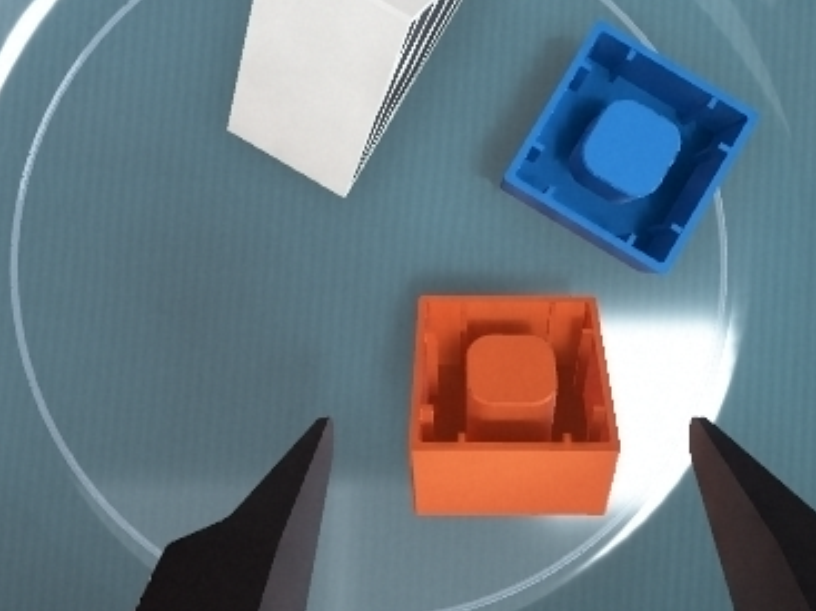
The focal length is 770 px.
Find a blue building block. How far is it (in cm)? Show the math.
Position in the image: (670, 129)
Endpoints: (579, 235), (679, 67)
Size in pixels = sqrt((679 - 579)^2 + (235 - 67)^2) = 196 px
Real size: about 3.3 cm
Distance from the camera = focal length * real size / size in pixels = 770 * 3.3 / 196 = 13.0 cm
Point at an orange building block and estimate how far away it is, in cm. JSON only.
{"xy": [505, 449], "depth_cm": 11.6}
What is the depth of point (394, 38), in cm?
12.7
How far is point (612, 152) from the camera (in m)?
0.131
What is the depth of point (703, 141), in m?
0.149
